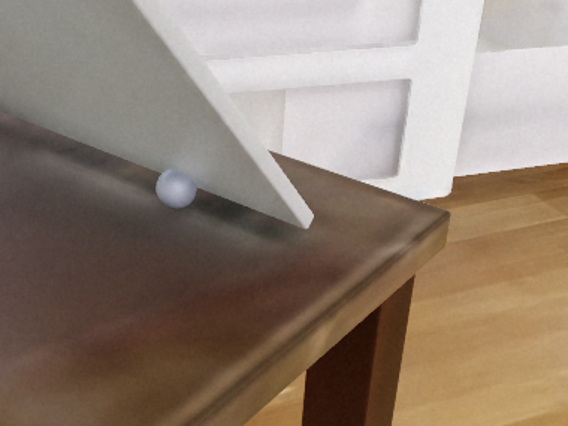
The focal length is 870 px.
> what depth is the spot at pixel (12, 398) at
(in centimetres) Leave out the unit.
14.7
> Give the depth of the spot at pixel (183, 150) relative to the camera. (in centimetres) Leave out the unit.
18.8
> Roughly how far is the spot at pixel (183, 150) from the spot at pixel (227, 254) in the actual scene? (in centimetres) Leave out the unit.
2.5
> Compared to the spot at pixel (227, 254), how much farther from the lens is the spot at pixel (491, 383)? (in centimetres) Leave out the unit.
26.5
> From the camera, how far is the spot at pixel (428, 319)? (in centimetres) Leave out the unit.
50.7
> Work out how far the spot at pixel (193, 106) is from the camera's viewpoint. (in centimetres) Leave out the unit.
15.8
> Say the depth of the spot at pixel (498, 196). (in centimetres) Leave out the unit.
65.4
